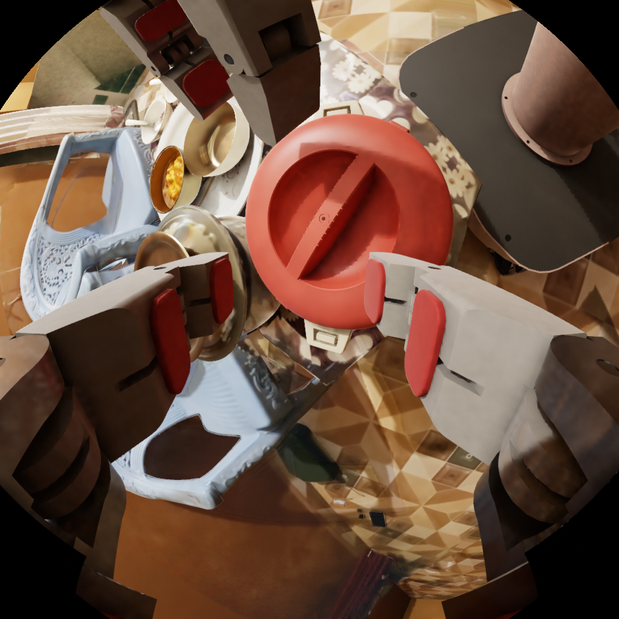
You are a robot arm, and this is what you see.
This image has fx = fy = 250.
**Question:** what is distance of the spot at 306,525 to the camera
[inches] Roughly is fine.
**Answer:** 41 in

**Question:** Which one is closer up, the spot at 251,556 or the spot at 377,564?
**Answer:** the spot at 251,556

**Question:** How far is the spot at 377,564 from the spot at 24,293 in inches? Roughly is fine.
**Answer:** 92 in

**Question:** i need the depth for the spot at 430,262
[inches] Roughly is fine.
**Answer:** 6 in

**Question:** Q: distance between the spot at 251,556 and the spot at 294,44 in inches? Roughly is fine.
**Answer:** 57 in

